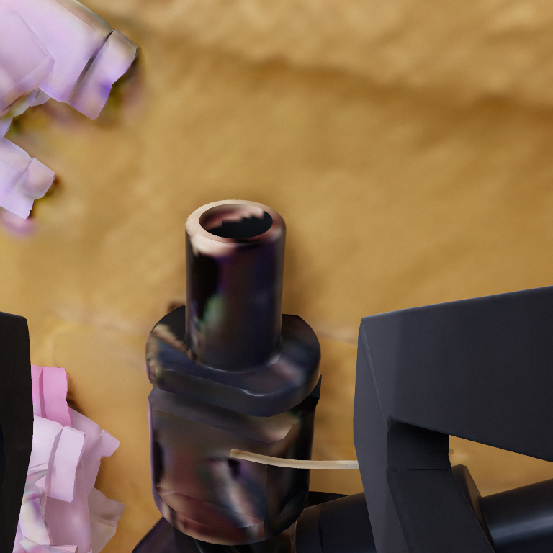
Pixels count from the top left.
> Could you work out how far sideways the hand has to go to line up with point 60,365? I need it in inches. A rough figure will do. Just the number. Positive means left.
1
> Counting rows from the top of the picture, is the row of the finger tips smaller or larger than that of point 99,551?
Smaller
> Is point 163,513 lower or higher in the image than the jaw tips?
Lower
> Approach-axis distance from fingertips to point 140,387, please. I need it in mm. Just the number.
54
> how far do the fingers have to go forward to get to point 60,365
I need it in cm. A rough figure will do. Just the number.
5
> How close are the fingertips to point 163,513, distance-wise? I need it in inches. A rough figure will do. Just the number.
2
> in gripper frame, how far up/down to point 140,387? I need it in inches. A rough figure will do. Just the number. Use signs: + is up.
-1
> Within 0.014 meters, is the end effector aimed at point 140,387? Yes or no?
No
